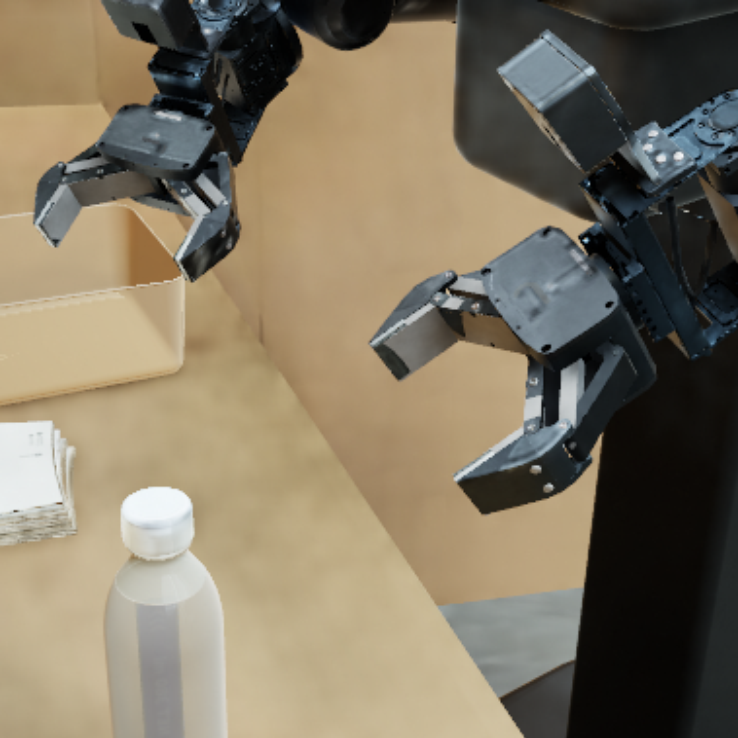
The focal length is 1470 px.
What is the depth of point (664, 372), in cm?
121.5
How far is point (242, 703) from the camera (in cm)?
85.9
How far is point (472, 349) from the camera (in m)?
2.055
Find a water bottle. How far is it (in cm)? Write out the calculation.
Location: (187, 719)
Edge pixels: (105, 665), (225, 660)
Apparent size = √((225 - 105)² + (665 - 660)²) = 120 px
Physical size ≈ 5.6 cm
Depth = focal length · physical size / apparent size = 1470 · 5.6 / 120 = 68.6 cm
